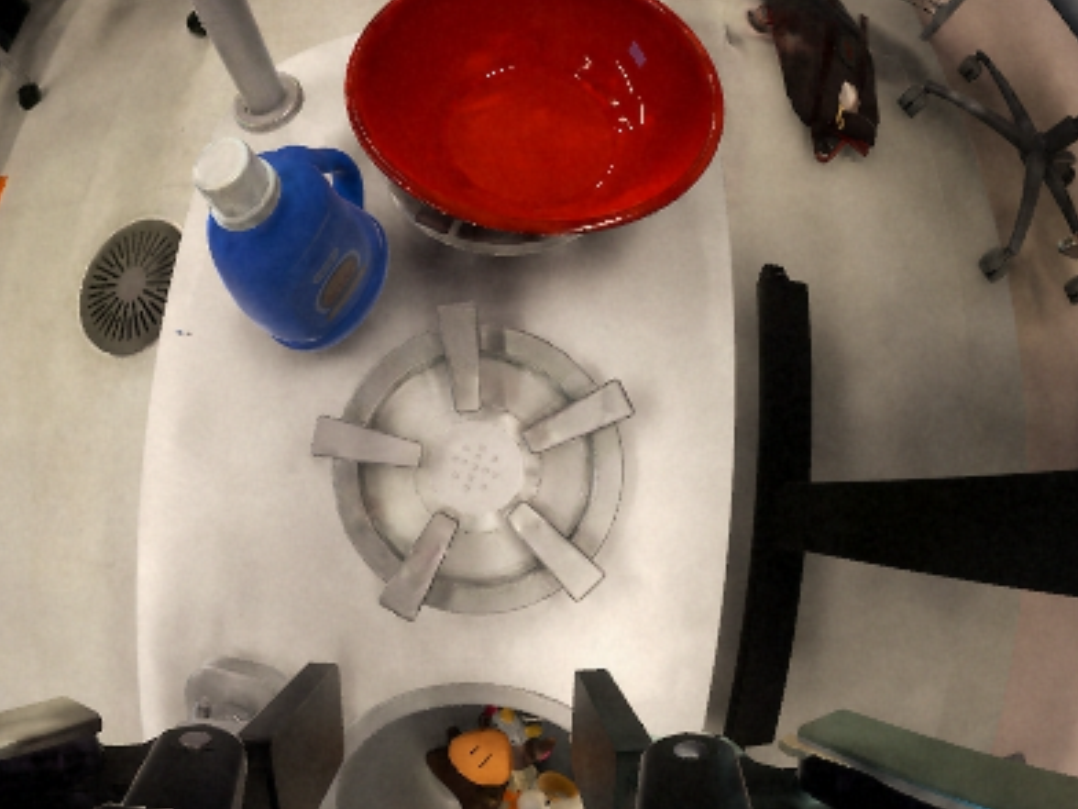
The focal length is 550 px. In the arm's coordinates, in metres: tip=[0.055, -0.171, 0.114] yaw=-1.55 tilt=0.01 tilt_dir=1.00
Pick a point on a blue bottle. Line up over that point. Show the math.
Blue bottle: pixel (306, 265)
Where the gripper would land: (475, 587)
Error right in the picture ≈ -0.057 m
Error up in the picture ≈ 0.121 m
Picture right, in the arm's axes = (cos(yaw), sin(yaw)) = (cos(-1.55), sin(-1.55)) = (0.021, -1.000)
Picture up, in the arm's axes = (-sin(yaw), cos(yaw)) = (1.000, 0.021)
Move = error right × picture right + error up × picture up = -0.057 × (0.021, -1.000) + 0.121 × (1.000, 0.021) = (0.120, 0.060) m
New position = tip + move = (0.055, -0.171) + (0.120, 0.060) = (0.175, -0.111) m
Length of the move = √(0.120² + 0.060²) = 0.134 m
Lined up already (within 0.02 m)? 0.134 ≥ 0.02, so no
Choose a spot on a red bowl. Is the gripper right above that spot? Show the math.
Red bowl: pixel (543, 78)
Where the gripper would land: (475, 587)
Error right in the picture ≈ 0.035 m
Error up in the picture ≈ 0.248 m
Picture right, in the arm's axes = (cos(yaw), sin(yaw)) = (cos(-1.55), sin(-1.55)) = (0.021, -1.000)
Picture up, in the arm's axes = (-sin(yaw), cos(yaw)) = (1.000, 0.021)
Move = error right × picture right + error up × picture up = 0.035 × (0.021, -1.000) + 0.248 × (1.000, 0.021) = (0.249, -0.030) m
New position = tip + move = (0.055, -0.171) + (0.249, -0.030) = (0.304, -0.201) m
Length of the move = √(0.249² + (-0.030)²) = 0.251 m
Lined up (within 0.02 m)? 0.251 ≥ 0.02, so no
